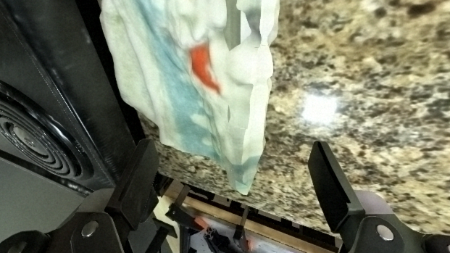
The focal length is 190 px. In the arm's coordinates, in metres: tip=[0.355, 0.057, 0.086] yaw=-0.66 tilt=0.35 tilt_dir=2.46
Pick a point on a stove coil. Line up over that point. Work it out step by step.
Stove coil: at (22, 133)
Spot straight below the gripper: (236, 128)
Error right in the picture: about -0.294 m
Error up in the picture: about -0.091 m
Picture right, in the arm's axes = (cos(yaw), sin(yaw)) = (cos(-0.66), sin(-0.66)) = (0.790, -0.613)
Picture up, in the arm's axes = (-sin(yaw), cos(yaw)) = (0.613, 0.790)
Move = error right * picture right + error up * picture up = -0.294 * (0.790, -0.613) + (-0.091) * (0.613, 0.790) = (-0.288, 0.108) m
New position = tip + move = (0.355, 0.057) + (-0.288, 0.108) = (0.067, 0.165) m
Distance to move = sqrt((-0.288)^2 + 0.108^2) = 0.308 m
Lined up already (within 0.02 m)? 0.308 >= 0.02, so no
